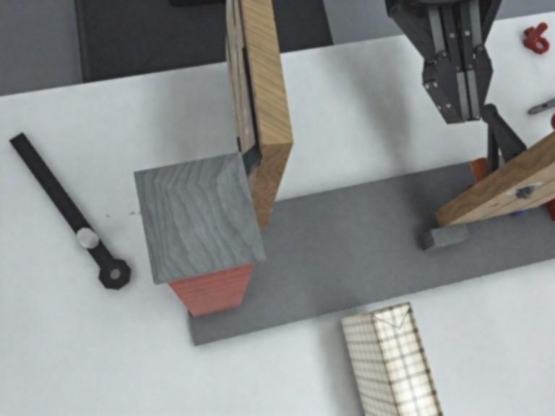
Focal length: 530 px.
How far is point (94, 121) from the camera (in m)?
0.49
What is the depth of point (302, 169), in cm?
49.8
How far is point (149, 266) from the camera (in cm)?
45.9
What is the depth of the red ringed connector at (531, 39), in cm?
57.8
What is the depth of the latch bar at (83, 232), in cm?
48.4
